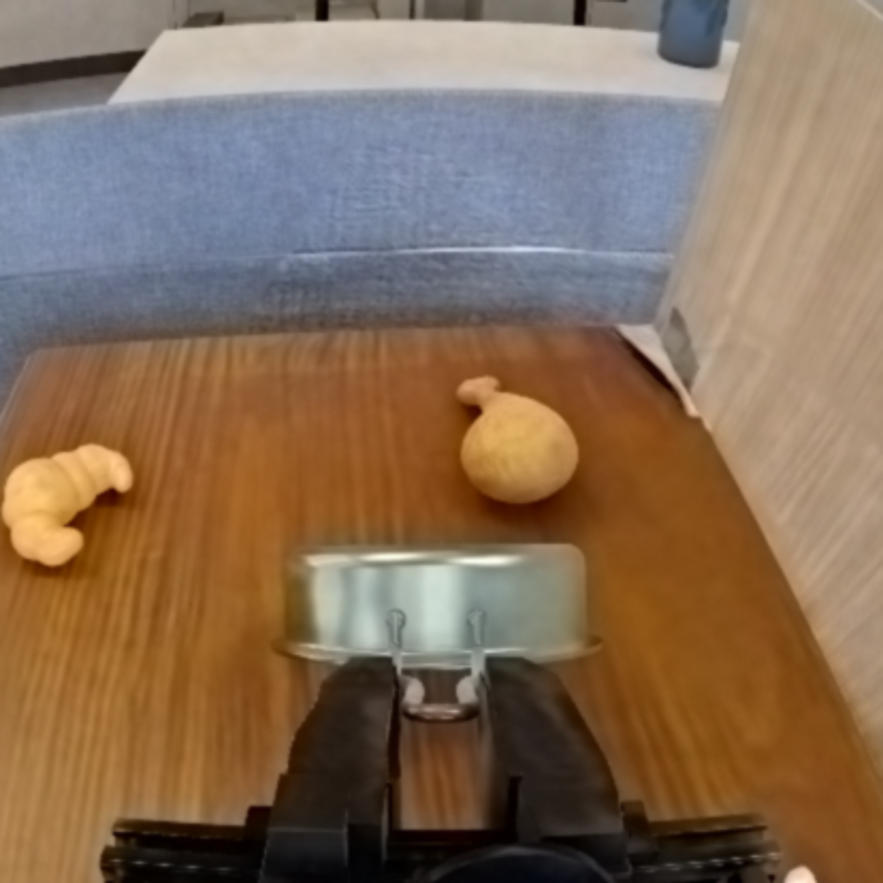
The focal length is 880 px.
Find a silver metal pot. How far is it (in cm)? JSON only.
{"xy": [468, 583], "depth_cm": 21.8}
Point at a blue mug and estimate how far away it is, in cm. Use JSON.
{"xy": [702, 11], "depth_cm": 87.2}
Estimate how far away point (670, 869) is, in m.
0.112
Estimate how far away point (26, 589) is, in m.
0.318
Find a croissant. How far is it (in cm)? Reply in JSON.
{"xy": [79, 476], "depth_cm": 34.0}
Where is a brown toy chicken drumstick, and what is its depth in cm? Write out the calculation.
Pixel: (523, 468)
Edges: (463, 443), (573, 435)
Size in pixels = √((573 - 463)² + (443 - 435)²) = 110 px
Physical size ≈ 4.4 cm
Distance = focal length · physical size / size in pixels = 880 · 4.4 / 110 = 35.2 cm
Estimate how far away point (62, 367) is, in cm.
43.5
